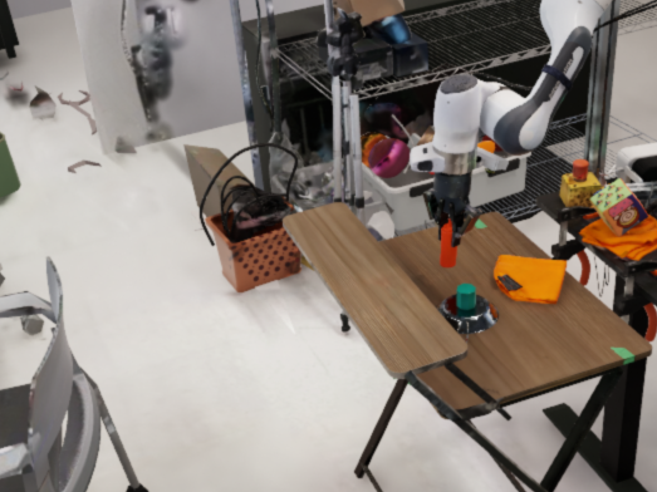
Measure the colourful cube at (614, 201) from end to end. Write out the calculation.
True span ≈ 10.3 cm
Endpoints: (605, 188), (632, 227)
Span in the image = √((632 − 605)² + (227 − 188)²) = 47 px
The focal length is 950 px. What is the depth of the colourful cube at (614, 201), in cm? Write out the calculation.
Distance from the camera = focal length × true span ÷ span in the image = 950 × 10.3 ÷ 47 = 208.2 cm
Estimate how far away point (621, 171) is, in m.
2.28
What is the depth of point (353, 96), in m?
2.87
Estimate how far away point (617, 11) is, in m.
2.10
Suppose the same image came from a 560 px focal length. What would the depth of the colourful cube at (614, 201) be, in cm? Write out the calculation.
Distance from the camera = focal length × true span ÷ span in the image = 560 × 10.3 ÷ 47 = 122.7 cm
